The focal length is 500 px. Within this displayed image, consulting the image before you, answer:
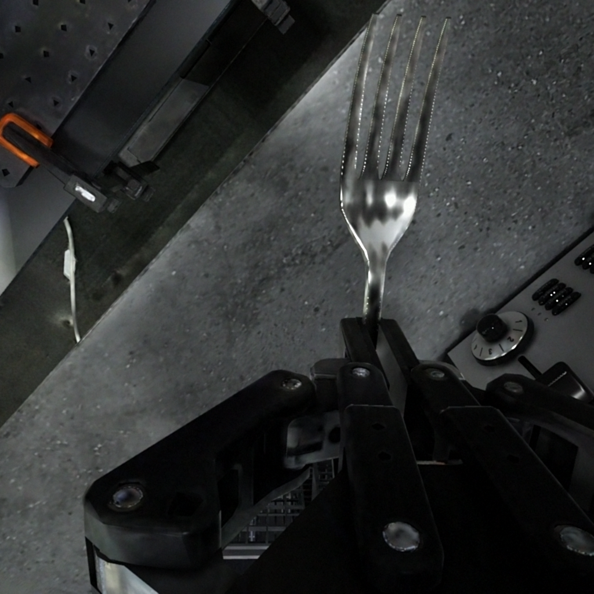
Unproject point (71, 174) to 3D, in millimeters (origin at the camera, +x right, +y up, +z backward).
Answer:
(-181, 99, -399)

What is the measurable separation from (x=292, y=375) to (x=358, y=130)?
0.245ft

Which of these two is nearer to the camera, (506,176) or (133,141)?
(506,176)

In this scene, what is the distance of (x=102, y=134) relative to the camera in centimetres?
42.7

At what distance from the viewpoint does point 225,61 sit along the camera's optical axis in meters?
1.135

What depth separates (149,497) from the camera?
0.271 ft

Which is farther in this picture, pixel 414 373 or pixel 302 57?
pixel 302 57

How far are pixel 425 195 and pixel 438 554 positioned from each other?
1.151 ft

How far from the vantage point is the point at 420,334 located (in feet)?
1.422

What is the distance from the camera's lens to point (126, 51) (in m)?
0.405

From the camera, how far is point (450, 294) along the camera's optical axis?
42.1 cm

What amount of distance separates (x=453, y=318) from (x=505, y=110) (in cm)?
16.9

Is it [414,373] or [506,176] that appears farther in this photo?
[506,176]

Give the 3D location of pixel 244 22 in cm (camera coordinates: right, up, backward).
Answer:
(-12.3, 64.3, -116.4)

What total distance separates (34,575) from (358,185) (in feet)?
1.864

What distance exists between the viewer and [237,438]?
0.330ft

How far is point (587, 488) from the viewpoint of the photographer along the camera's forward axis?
4.32 inches
